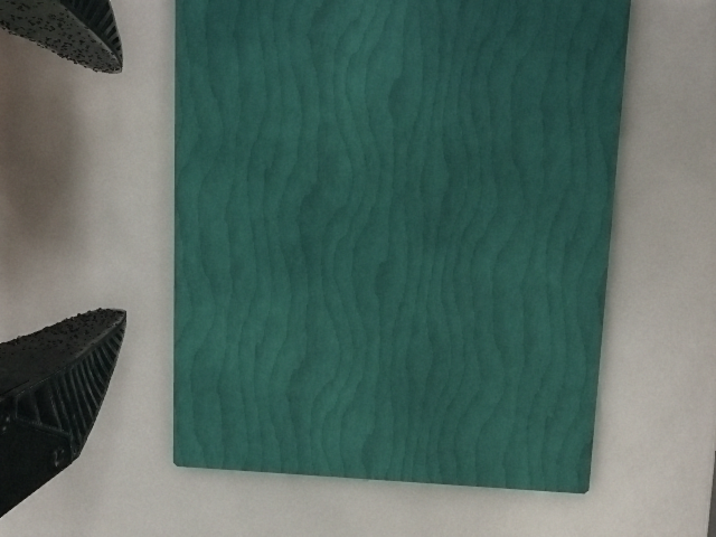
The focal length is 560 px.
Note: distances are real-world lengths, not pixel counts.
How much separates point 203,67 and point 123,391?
0.406 feet

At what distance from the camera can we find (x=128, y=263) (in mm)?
209

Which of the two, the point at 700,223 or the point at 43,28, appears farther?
the point at 700,223

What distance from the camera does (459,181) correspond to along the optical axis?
19.4cm

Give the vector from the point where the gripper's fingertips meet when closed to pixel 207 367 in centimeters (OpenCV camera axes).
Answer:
(2.4, 6.3, 1.2)

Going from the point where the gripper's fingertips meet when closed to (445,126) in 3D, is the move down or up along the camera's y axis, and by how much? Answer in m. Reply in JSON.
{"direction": "up", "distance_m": 0.023}

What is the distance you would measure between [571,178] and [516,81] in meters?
0.04

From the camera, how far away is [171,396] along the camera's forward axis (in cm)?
21.3

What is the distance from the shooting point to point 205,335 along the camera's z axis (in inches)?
8.10

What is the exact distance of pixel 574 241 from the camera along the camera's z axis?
19.4 cm

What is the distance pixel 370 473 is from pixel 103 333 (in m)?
0.11

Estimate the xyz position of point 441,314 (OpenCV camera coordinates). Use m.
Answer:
(0.030, 0.017, 0.199)

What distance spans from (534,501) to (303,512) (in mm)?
87

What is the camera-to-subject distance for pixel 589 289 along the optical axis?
0.20 m

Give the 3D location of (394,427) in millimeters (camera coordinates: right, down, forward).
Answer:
(13, 58, 205)

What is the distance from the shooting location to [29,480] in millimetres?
124

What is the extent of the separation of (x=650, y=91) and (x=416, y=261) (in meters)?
0.10

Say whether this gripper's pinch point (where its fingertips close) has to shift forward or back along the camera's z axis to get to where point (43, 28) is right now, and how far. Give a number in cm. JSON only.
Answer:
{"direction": "back", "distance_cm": 5.1}

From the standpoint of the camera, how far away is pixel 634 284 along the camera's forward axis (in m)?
0.20

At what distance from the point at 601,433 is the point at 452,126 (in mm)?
123

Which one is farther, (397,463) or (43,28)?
(397,463)

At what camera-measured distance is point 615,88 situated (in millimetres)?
188

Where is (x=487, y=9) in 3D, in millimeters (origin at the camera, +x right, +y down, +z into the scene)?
(43, -87, 188)

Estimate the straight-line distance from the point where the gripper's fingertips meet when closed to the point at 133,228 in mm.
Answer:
17
